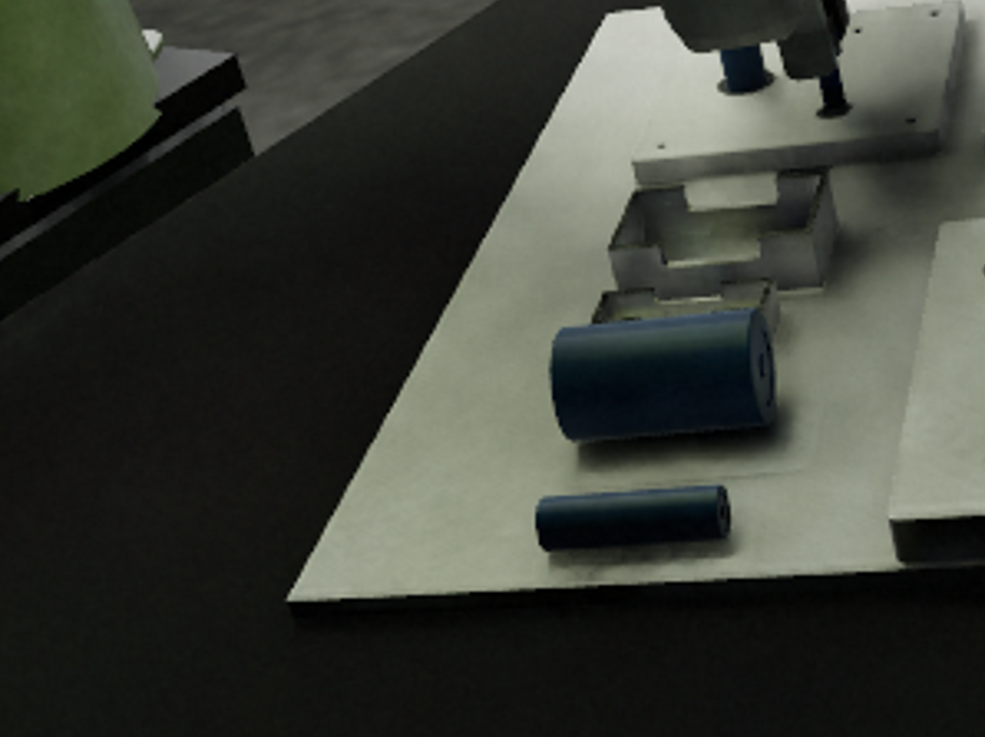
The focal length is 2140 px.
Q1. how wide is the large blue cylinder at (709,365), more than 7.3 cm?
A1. No.

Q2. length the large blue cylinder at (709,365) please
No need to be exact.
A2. Best guess, 6 cm.

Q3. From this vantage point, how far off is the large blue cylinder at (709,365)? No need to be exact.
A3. Maybe 59 cm.

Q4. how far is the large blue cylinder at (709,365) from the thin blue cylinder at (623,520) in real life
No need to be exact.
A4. Roughly 5 cm in a straight line.

